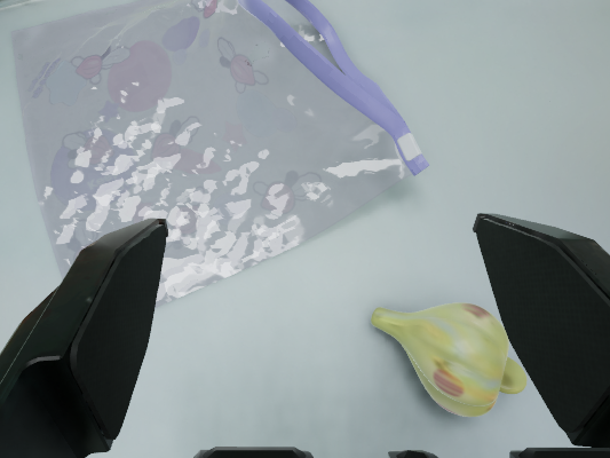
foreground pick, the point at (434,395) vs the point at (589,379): the point at (589,379)
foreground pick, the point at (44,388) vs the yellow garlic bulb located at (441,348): the point at (44,388)
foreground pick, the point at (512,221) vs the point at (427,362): the point at (512,221)
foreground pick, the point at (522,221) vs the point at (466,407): the point at (522,221)
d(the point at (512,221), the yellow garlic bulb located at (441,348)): 13.8 centimetres
